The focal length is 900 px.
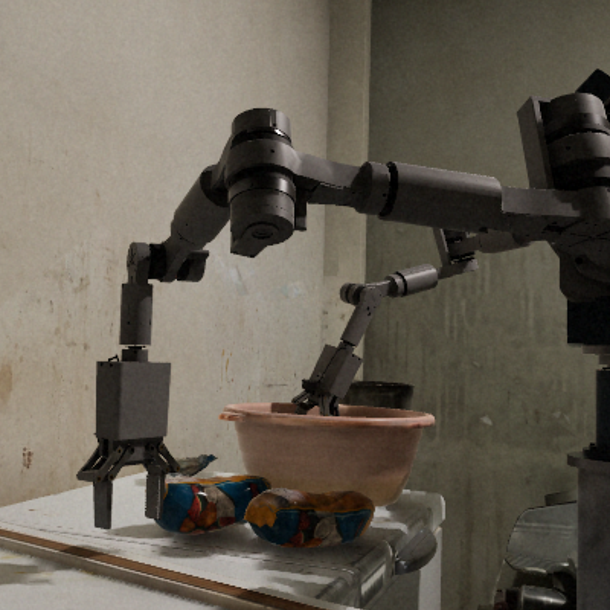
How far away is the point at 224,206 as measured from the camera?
966mm

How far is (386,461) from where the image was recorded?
164.4 centimetres

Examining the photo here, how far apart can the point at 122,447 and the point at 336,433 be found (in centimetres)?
60.1

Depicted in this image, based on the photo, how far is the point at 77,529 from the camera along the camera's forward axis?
1.332 m

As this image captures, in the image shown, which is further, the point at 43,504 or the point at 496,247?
the point at 496,247

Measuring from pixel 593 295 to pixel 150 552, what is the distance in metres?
0.667

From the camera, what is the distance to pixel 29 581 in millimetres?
1028

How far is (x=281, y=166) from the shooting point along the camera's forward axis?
0.849m

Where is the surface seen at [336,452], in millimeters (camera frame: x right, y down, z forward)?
(52, 259, 1607)

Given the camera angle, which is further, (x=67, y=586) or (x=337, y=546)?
(x=337, y=546)

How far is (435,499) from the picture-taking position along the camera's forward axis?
1.845 meters

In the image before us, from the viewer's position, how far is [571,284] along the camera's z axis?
3.863 ft

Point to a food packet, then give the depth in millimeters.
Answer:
(273, 520), 1276 millimeters

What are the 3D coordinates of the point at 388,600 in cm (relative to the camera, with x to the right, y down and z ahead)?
(12.1, 44.2, 138.3)

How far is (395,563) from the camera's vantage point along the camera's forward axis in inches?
55.29

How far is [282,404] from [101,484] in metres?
0.918

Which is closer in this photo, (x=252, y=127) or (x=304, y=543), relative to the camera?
(x=252, y=127)

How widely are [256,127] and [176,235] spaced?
0.220 m
